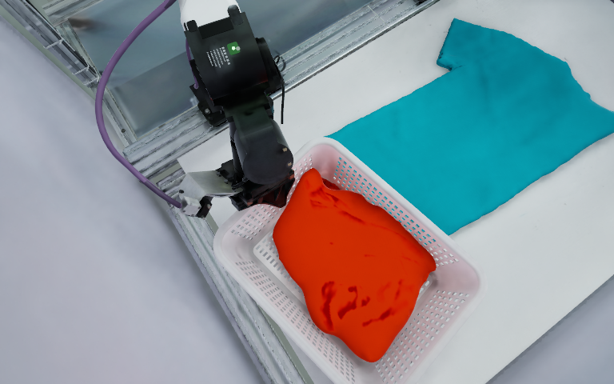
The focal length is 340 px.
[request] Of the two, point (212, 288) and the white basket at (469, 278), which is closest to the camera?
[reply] It looks like the white basket at (469, 278) is nearer.
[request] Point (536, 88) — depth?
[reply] The camera is 76.7cm from point (536, 88).
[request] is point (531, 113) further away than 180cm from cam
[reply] no
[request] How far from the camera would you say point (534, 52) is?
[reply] Somewhere near 78.2cm.
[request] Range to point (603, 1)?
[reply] Estimated at 84.2cm.
